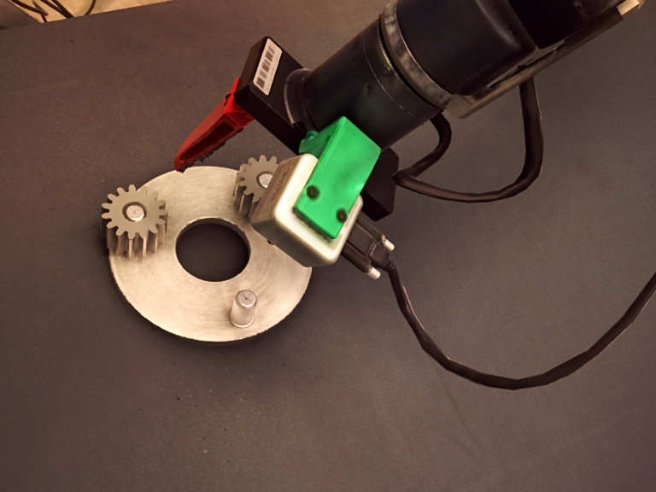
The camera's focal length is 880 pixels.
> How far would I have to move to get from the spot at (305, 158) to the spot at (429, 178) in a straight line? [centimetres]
27 cm
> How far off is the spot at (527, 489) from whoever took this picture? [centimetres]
56 cm
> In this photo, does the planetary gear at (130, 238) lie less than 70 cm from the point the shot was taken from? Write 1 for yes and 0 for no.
1
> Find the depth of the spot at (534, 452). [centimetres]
58 cm
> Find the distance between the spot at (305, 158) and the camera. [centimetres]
43 cm
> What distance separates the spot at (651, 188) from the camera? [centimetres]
72 cm
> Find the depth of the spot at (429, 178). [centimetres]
68 cm
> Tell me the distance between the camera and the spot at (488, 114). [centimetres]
73 cm
